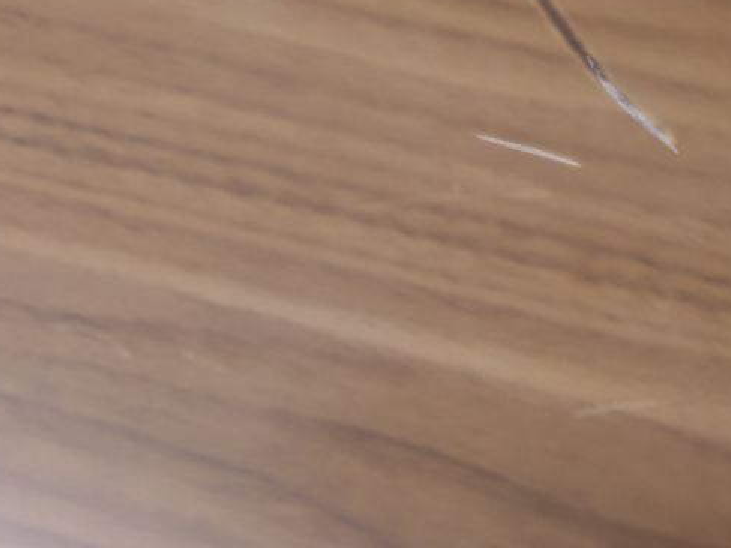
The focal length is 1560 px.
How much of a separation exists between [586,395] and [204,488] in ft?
0.212

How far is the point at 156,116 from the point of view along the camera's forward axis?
0.272 meters

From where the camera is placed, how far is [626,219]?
10.57 inches

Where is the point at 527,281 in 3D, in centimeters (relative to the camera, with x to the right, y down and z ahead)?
(2.8, 0.1, 26.5)

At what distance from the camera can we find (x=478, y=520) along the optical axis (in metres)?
0.255

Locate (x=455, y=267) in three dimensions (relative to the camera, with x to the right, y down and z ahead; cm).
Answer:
(1.5, -0.1, 26.6)

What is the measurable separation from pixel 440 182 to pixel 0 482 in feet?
0.292

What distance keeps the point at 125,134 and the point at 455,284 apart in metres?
0.063

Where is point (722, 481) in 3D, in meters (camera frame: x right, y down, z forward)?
(0.059, 0.034, 0.257)

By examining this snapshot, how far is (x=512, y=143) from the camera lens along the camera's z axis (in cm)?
27.2

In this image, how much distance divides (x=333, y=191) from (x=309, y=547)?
60mm

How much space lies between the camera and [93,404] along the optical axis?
0.259 metres

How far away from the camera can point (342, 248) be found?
0.875ft

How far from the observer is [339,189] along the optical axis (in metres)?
0.269

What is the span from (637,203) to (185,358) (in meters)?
0.082

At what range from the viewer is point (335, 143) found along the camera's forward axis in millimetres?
271

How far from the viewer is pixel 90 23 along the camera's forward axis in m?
0.277
